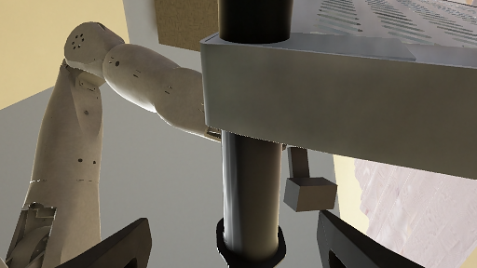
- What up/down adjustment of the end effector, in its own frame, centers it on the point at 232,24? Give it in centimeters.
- 7.5 cm up.
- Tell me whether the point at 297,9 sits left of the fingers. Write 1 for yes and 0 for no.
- 0
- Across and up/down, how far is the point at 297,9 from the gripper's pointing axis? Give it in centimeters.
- 4.2 cm to the right, 8.5 cm up.
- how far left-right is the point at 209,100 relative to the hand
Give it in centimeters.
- 1.0 cm to the left.
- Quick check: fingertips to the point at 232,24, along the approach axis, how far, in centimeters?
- 2.0 cm.
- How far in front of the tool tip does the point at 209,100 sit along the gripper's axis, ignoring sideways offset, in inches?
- 0.9 in.
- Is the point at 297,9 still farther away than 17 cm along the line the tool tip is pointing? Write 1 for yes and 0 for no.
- 0
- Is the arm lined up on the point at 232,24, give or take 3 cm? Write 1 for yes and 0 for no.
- 0
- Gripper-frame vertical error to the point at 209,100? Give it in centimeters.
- 4.6 cm up.
